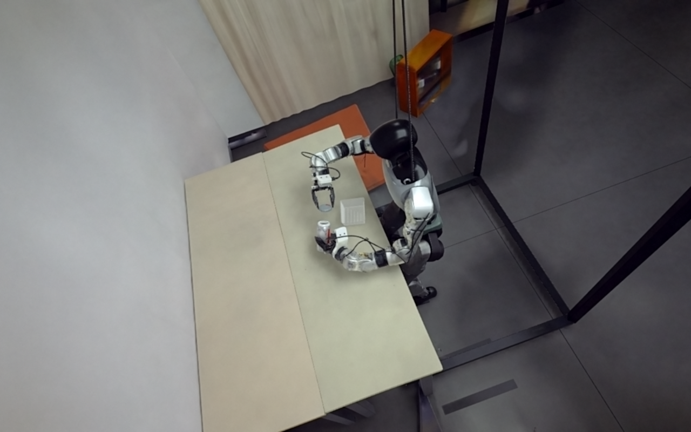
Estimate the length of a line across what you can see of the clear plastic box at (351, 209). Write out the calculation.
Physical size ≈ 10.9 cm
Edge pixels: (351, 198), (353, 225)
Size in pixels = √((353 - 351)² + (225 - 198)²) = 27 px
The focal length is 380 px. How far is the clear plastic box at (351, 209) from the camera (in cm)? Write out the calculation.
Distance = focal length · physical size / size in pixels = 380 · 10.9 / 27 = 153.4 cm
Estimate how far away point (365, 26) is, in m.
2.681
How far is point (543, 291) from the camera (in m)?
2.010
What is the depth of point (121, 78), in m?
1.625
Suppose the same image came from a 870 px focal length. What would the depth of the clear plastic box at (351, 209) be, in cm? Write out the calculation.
Distance = focal length · physical size / size in pixels = 870 · 10.9 / 27 = 351.2 cm
